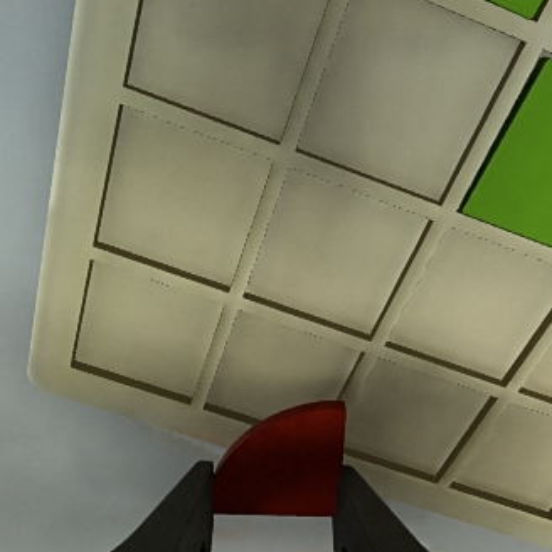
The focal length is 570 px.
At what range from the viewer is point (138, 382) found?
0.393ft

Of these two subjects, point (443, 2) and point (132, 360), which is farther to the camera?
point (132, 360)

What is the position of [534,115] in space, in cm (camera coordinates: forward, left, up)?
(8.9, -3.9, 2.4)

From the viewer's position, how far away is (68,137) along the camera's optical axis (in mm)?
95

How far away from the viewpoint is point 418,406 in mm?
119

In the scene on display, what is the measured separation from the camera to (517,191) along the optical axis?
0.309 feet

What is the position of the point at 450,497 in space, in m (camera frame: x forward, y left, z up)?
(0.127, -0.040, -0.051)

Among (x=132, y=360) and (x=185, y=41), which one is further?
(x=132, y=360)

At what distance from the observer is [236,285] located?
0.106 metres

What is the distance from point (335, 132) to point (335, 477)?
6.2 cm

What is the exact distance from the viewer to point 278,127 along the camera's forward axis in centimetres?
9.5

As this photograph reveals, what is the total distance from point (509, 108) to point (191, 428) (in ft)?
0.285

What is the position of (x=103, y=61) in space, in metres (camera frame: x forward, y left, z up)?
(0.089, 0.027, 0.033)

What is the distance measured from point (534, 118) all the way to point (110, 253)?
7.4 centimetres

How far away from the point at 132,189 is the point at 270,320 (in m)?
0.036

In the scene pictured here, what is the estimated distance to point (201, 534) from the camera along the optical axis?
90mm

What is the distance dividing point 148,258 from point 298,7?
0.050m

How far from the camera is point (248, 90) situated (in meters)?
0.092

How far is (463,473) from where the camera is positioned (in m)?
0.127

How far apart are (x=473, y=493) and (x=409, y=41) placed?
97 millimetres
